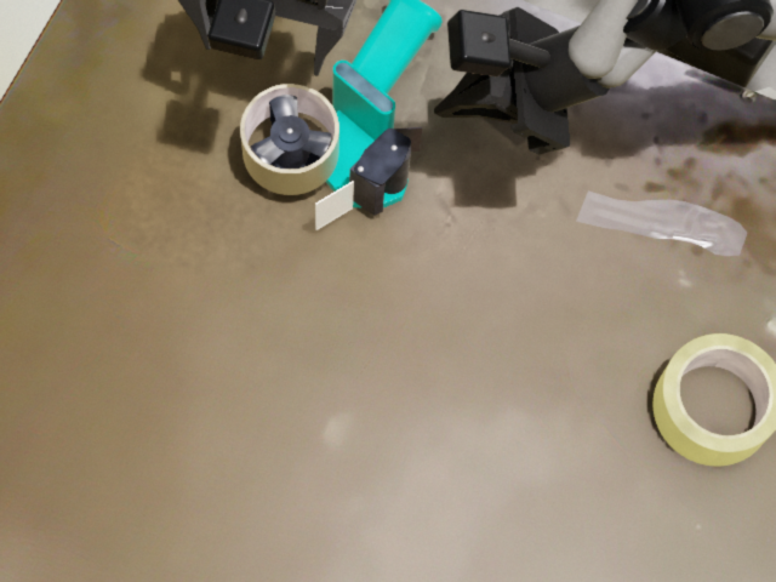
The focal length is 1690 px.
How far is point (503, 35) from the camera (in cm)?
124.9
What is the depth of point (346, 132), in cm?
150.1
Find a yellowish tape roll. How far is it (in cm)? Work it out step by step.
Position in the image: (742, 359)
Edge pixels: (714, 333), (714, 465)
Size in pixels = 465 - 333 = 132 px
Real size: about 10.9 cm
Depth = focal length * real size / size in pixels = 1690 * 10.9 / 132 = 139.6 cm
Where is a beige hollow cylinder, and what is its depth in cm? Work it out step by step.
Position in the image: (307, 104)
Edge pixels: (289, 83), (289, 195)
Size in pixels = 195 - 83 = 112 px
Real size: about 9.6 cm
Depth = focal length * real size / size in pixels = 1690 * 9.6 / 112 = 144.9 cm
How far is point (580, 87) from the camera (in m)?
1.28
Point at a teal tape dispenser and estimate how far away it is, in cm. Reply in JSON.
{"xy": [377, 186], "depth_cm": 141.6}
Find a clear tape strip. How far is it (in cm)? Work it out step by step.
Position in the image: (718, 238)
Edge pixels: (584, 200), (745, 238)
Size in pixels = sqrt((745 - 584)^2 + (238 - 200)^2) = 165 px
Real size: about 14.6 cm
Depth = focal length * real size / size in pixels = 1690 * 14.6 / 165 = 149.5 cm
